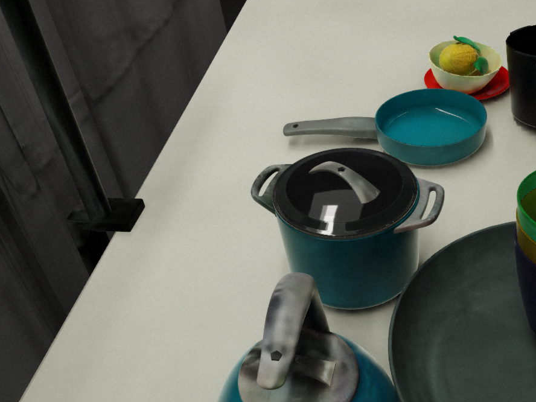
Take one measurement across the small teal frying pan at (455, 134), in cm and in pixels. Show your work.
Real size ≈ 21.5 cm
Opposite edges: (283, 127), (485, 127)
Apparent size = 485 - 283 = 202 px
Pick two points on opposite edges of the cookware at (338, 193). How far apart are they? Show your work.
Real size ≈ 11.0 cm
Opposite edges: (272, 197), (417, 189)
Apparent size = √((417 - 272)² + (197 - 189)²) = 145 px
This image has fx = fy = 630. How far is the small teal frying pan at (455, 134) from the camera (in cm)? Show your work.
Distance = focal length × real size / apparent size = 630 × 21.5 / 202 = 67.1 cm
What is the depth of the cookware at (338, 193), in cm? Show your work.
Distance = focal length × real size / apparent size = 630 × 11.0 / 145 = 47.8 cm
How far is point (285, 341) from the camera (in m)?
0.329
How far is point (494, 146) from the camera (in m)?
0.650
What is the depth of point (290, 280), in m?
0.366
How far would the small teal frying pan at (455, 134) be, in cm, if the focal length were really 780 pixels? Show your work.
Distance = focal length × real size / apparent size = 780 × 21.5 / 202 = 83.0 cm
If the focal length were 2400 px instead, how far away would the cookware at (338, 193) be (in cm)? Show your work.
Distance = focal length × real size / apparent size = 2400 × 11.0 / 145 = 182.1 cm
